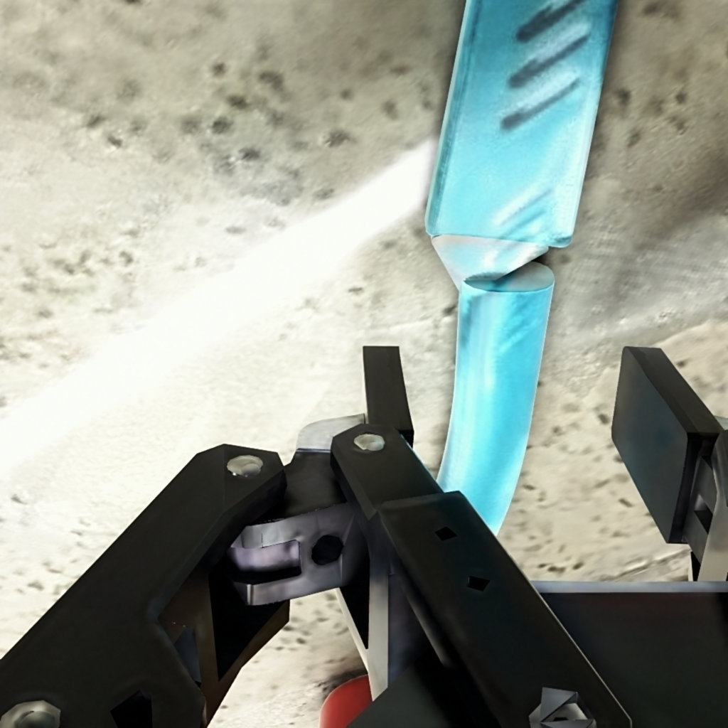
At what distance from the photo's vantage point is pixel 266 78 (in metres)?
0.149

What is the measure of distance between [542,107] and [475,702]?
10.3cm

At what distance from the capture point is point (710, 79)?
0.494 ft

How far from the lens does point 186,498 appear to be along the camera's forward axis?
110 mm

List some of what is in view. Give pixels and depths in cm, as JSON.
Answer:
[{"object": "light blue knife", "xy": [520, 65], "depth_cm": 13.9}]

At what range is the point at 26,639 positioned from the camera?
0.282 ft

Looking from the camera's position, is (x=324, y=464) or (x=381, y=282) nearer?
(x=324, y=464)

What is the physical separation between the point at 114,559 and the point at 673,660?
0.207ft

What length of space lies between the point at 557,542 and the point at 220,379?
0.108m

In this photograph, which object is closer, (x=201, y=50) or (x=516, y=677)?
(x=516, y=677)

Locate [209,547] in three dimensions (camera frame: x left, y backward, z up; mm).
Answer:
(19, -102, -22)

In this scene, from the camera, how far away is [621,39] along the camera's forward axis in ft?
0.477

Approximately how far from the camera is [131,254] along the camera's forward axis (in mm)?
172

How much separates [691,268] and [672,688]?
11.3 centimetres

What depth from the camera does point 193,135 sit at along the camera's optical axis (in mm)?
155

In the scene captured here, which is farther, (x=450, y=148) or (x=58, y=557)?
(x=58, y=557)

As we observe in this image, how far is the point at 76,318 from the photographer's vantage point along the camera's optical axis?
0.182 meters

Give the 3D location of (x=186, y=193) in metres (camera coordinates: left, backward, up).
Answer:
(0.035, -0.163, 0.033)
